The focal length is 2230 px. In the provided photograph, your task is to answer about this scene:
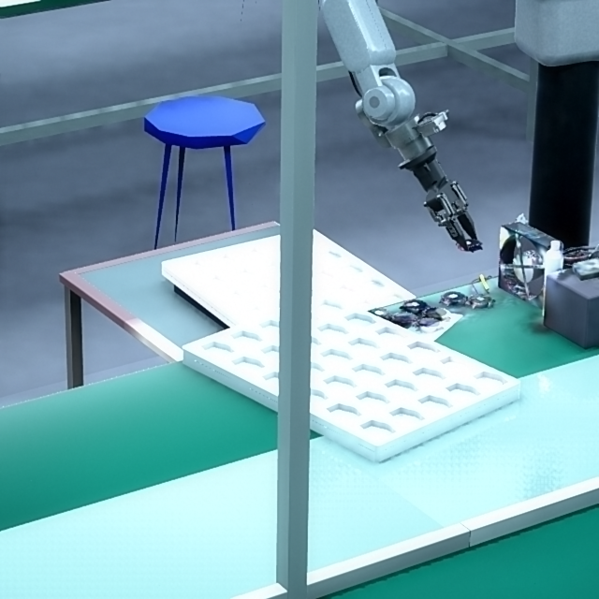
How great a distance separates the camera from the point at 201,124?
223.97 inches

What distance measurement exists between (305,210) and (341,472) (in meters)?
0.71

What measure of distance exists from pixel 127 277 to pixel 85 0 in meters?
1.50

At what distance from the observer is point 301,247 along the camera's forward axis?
2878 millimetres

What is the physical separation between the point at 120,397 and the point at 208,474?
30.0cm

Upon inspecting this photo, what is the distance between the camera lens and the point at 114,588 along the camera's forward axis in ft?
10.30

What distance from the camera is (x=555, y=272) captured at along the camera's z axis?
3906mm

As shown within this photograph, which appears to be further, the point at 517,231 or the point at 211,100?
the point at 211,100

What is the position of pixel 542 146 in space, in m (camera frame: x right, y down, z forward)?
(0.496, -0.312, 4.552)

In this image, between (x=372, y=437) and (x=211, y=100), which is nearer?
(x=372, y=437)

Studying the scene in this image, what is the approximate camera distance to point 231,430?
357.0 cm

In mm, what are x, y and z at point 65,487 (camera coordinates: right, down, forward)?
(-357, 286, 3399)

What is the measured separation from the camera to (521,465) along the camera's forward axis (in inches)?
136.97

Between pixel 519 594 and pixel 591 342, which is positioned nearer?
pixel 519 594

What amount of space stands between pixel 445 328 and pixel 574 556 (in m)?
0.77

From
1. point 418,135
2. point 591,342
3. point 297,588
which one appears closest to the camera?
point 297,588

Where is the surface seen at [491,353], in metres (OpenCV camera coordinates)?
(0.331, 0.093, 3.840)

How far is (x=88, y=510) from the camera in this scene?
3.33 metres

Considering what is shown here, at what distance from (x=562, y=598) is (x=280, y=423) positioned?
19.16 inches

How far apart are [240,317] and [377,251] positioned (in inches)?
78.65

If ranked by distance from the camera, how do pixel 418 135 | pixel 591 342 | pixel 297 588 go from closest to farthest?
pixel 297 588 < pixel 591 342 < pixel 418 135

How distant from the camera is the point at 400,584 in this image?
3160mm

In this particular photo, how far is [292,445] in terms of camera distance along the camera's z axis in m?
2.99
